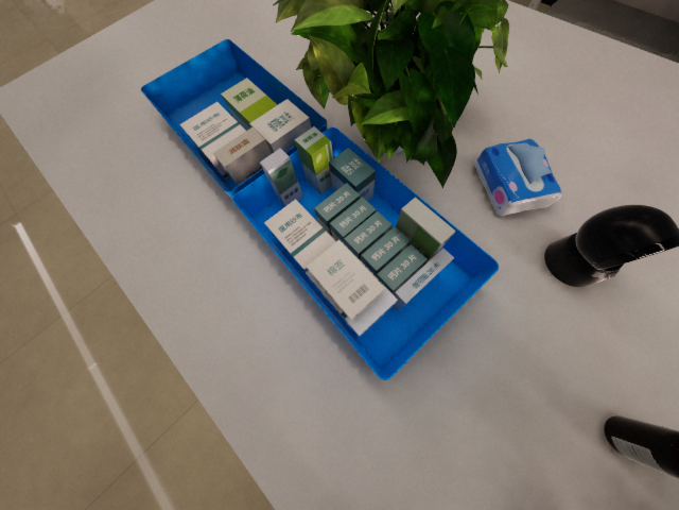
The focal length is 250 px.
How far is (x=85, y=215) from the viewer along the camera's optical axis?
1.714 feet

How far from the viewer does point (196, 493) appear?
936 millimetres

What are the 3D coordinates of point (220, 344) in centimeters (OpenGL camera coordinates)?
(-19.9, -14.9, -41.1)

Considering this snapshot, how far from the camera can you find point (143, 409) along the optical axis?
104.9 cm

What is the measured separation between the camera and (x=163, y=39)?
2.371ft

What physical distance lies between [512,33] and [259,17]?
2.297 feet

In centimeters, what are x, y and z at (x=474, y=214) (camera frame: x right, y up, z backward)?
(25.4, 7.7, -46.3)

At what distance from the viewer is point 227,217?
0.50 m

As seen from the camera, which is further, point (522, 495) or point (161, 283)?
point (161, 283)

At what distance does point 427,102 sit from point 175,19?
0.92 m

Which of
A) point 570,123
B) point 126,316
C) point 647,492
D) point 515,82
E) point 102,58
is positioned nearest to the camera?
point 647,492

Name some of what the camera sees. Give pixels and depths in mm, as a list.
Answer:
- potted plant [428, 77]: 315 mm
- flat white medicine box [357, 279]: 332 mm
- green medicine box [316, 173]: 437 mm
- black rounded gadget [584, 253]: 350 mm
- teal medicine box [365, 239]: 368 mm
- dark brown medicine bottle [653, 448]: 278 mm

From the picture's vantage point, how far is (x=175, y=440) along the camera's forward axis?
100.2cm

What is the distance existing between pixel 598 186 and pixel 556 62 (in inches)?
13.75

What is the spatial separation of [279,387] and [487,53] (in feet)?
2.85

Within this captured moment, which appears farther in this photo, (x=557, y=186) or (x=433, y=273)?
(x=557, y=186)

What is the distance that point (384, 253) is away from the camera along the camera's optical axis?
0.36 m

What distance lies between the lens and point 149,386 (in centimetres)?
108.0
